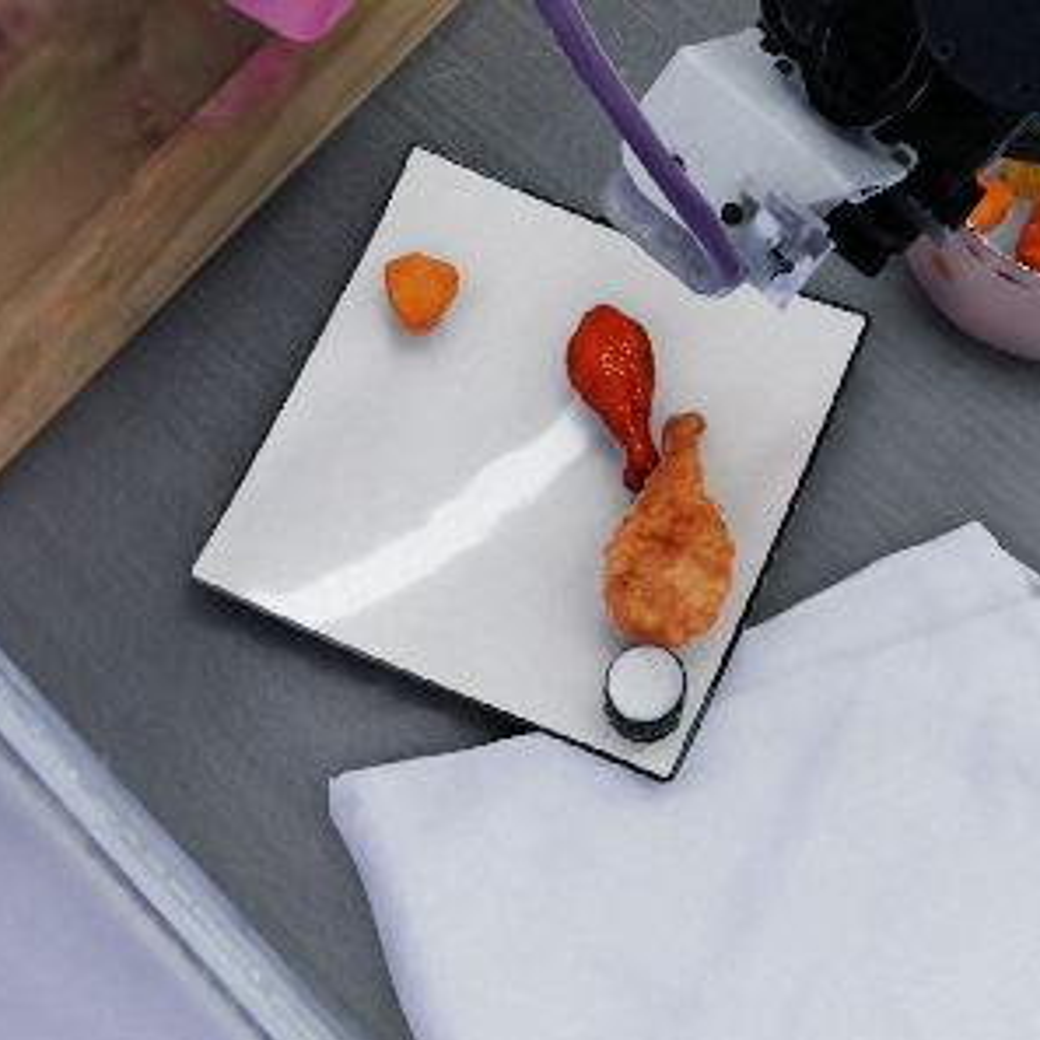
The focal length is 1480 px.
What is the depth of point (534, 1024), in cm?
56.5
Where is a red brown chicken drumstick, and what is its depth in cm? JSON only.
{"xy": [614, 362], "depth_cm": 60.7}
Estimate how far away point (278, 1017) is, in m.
0.609
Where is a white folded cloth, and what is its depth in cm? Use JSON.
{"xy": [716, 954], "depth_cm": 56.7}
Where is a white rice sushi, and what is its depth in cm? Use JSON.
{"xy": [632, 688], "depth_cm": 57.0}
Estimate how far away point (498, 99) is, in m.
0.677
